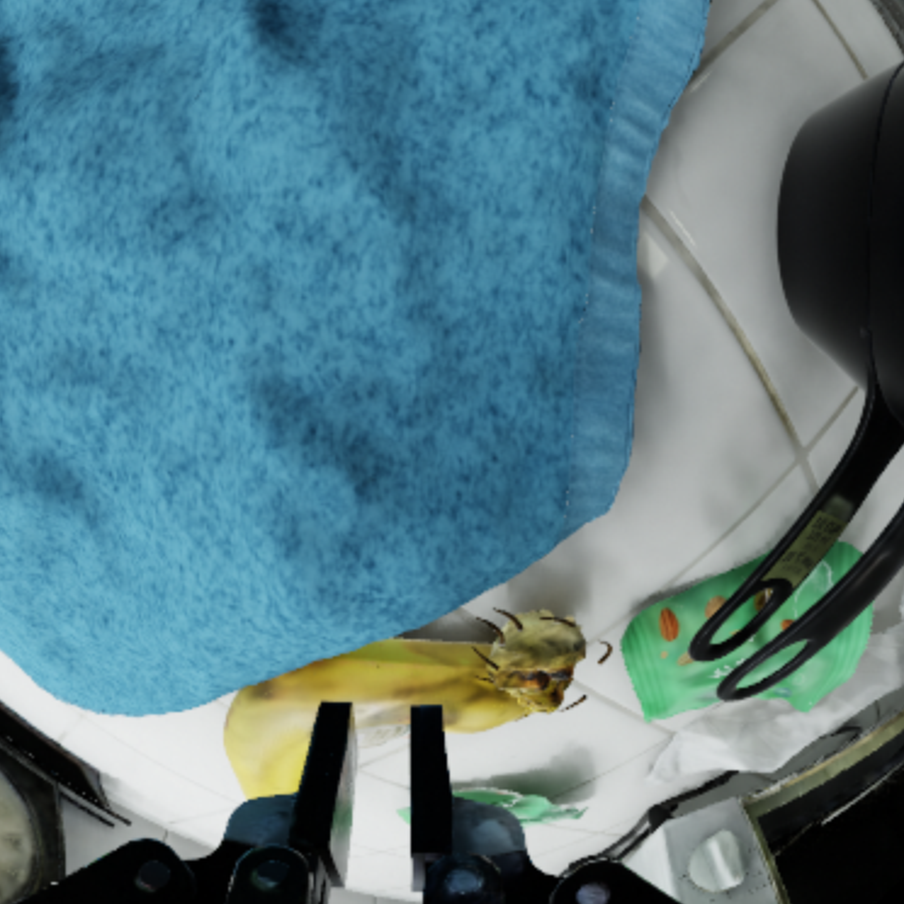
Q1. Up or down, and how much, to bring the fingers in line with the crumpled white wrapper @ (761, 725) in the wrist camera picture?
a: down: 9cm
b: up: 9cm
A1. a

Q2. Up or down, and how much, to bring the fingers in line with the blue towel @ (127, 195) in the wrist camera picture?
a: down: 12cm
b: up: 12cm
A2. b

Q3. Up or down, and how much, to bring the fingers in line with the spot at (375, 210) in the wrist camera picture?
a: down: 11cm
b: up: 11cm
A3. b

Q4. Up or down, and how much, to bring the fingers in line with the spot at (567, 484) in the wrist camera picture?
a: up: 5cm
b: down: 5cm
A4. a

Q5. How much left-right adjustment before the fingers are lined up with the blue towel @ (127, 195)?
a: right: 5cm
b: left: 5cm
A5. b

